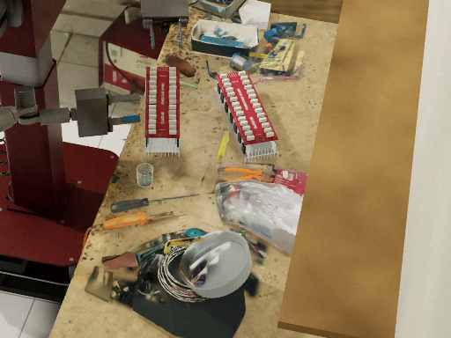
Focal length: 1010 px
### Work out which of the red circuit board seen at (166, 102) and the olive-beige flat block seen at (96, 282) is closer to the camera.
The olive-beige flat block

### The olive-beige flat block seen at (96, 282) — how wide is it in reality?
~0.06 m

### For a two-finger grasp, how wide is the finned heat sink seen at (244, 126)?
~0.12 m

